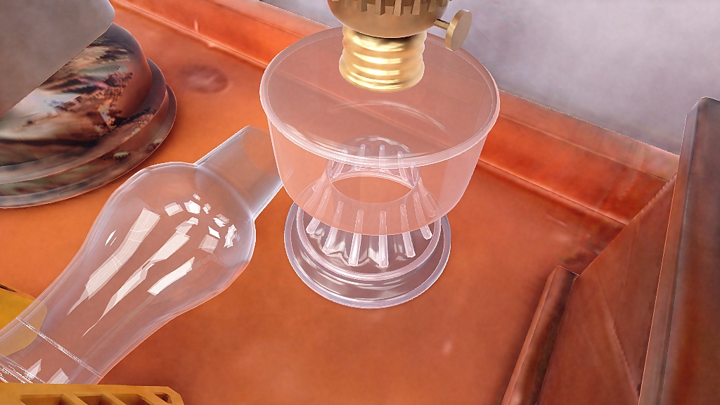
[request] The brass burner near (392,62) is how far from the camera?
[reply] Roughly 95 millimetres.
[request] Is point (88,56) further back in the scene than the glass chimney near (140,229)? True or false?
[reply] True.
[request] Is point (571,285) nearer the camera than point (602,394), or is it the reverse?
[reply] Point (602,394).
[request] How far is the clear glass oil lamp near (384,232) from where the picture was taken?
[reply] Roughly 111 millimetres.
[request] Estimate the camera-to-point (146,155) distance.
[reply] Roughly 188 millimetres.
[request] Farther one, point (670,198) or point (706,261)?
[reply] Point (670,198).
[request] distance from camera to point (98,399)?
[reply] Roughly 78 millimetres.
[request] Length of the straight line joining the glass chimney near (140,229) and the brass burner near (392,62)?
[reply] Roughly 84 millimetres.
